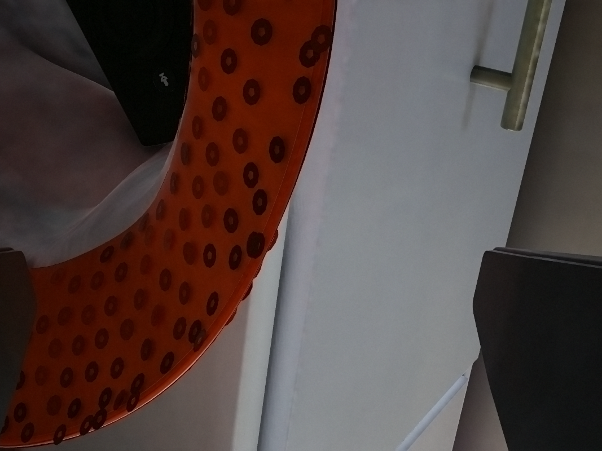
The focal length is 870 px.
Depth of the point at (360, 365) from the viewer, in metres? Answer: 0.382 m
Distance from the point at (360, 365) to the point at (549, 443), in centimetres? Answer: 29.0 cm
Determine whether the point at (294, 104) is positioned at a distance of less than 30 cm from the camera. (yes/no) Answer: yes
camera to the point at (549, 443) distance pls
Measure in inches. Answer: 3.7 in
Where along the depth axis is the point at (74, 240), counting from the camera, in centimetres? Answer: 20.8 cm
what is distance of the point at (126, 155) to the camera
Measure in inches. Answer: 10.5 in
